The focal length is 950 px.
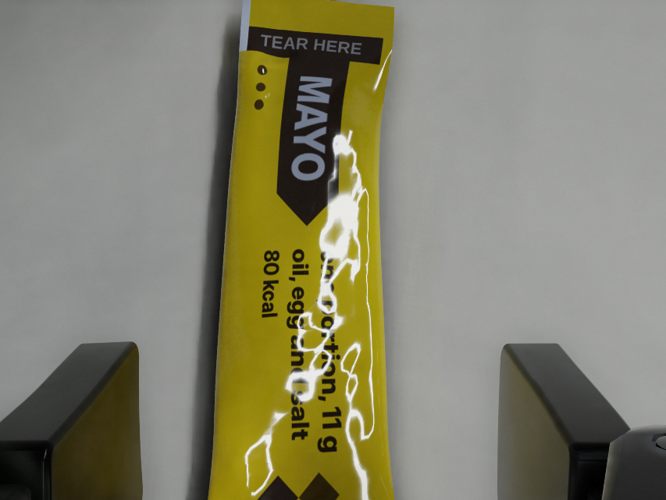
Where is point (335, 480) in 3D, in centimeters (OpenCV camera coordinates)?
(0.0, 3.5, 14.6)

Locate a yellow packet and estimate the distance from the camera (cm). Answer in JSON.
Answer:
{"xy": [305, 436], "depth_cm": 14.9}

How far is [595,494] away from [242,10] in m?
0.131

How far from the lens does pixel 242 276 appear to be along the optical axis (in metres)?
0.159

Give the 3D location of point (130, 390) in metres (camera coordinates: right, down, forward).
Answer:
(-0.024, 0.017, 0.115)

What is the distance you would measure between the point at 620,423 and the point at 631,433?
0.012 metres

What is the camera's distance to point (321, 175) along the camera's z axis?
0.549ft

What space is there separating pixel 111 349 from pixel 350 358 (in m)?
0.051

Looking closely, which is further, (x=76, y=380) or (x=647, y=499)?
(x=76, y=380)

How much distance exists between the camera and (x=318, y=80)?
0.177 meters

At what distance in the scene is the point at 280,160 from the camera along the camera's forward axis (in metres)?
0.168

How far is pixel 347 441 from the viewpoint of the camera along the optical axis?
0.149m

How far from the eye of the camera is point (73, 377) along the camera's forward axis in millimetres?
103

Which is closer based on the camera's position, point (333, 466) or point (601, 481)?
point (601, 481)

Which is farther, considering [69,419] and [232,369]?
[232,369]

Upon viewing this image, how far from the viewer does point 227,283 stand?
159mm

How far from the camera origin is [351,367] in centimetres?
15.4
